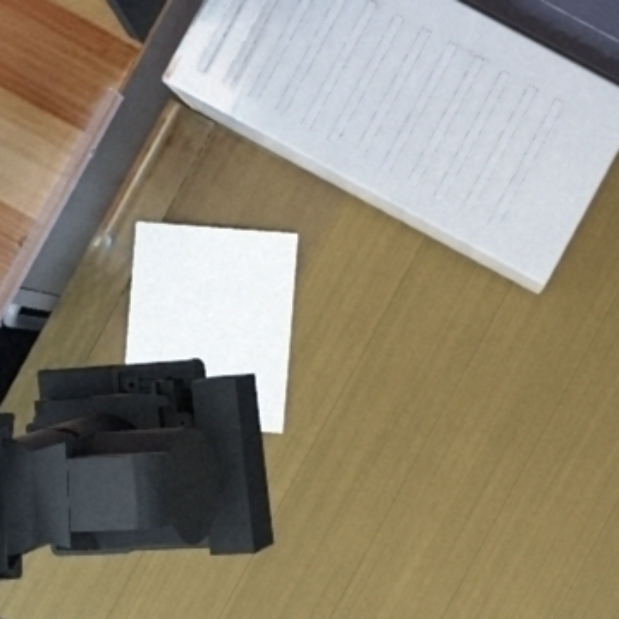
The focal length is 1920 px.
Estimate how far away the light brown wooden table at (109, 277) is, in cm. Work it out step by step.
Physical size ≈ 3.8 cm
Opposite edges: (80, 261), (127, 287)
Size in pixels = √((127 - 80)² + (287 - 261)²) = 54 px
Depth = focal length × physical size / size in pixels = 1920 × 3.8 / 54 = 135.1 cm
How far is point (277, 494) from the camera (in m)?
1.348
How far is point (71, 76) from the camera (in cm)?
121.8
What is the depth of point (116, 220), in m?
1.354
